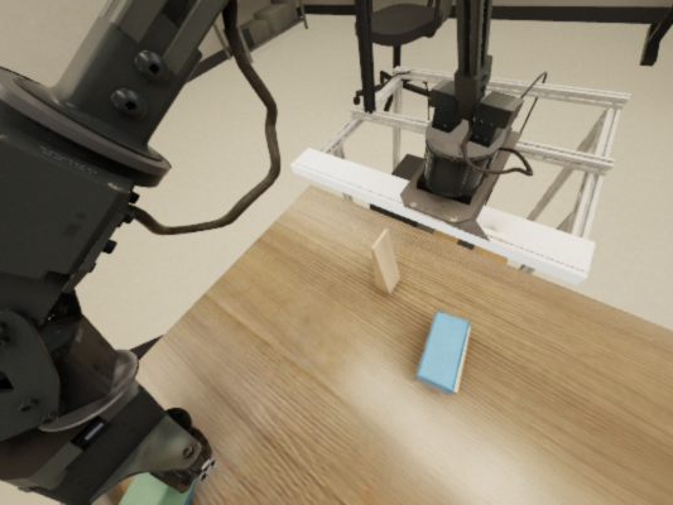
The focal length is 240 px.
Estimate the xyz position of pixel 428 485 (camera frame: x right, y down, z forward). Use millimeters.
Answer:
(81, 199, 200)

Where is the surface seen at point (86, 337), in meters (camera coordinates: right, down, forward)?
(-0.120, 0.042, 0.128)

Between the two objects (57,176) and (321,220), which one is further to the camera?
(321,220)

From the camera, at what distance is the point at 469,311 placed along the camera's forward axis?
267 mm

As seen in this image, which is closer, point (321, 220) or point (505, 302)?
point (505, 302)

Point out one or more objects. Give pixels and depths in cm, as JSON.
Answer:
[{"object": "thin wooden triangle", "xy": [383, 267], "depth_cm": 25.8}, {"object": "blue rectangular block", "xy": [432, 371], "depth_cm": 19.3}]

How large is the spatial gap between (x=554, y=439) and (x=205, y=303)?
15.98 inches

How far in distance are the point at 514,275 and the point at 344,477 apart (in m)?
0.278

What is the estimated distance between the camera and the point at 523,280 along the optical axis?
0.271m

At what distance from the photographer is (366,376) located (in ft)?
0.833

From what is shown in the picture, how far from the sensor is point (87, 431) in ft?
0.430

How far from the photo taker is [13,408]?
4.11 inches

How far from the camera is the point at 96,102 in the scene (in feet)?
0.272

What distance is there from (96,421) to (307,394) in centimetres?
16.8

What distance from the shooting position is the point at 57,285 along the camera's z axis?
0.095 metres

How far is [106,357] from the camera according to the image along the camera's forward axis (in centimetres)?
13.8

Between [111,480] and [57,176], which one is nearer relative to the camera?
[57,176]

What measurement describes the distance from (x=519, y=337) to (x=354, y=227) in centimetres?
24.1
